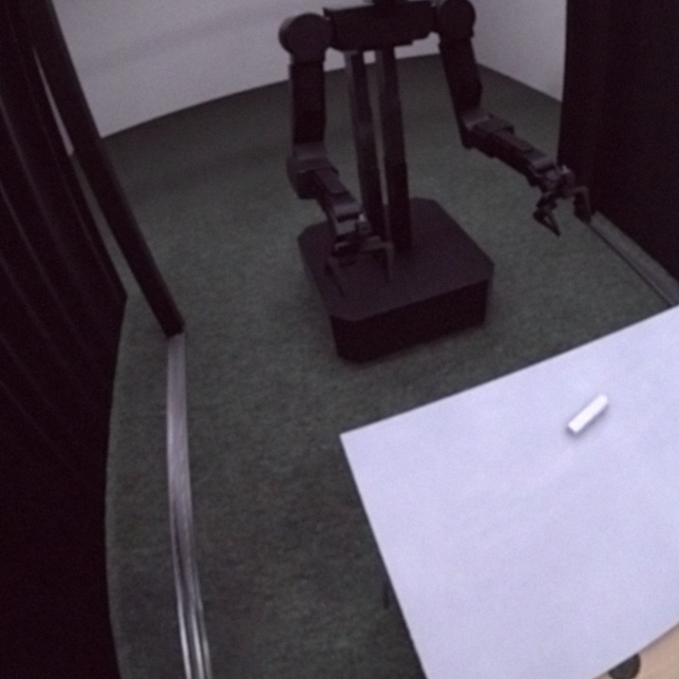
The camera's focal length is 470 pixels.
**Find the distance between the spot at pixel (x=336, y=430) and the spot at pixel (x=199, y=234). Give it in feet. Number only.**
4.9

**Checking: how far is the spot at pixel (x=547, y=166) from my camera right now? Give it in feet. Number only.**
3.3

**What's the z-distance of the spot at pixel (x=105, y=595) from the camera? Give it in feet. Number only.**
3.6

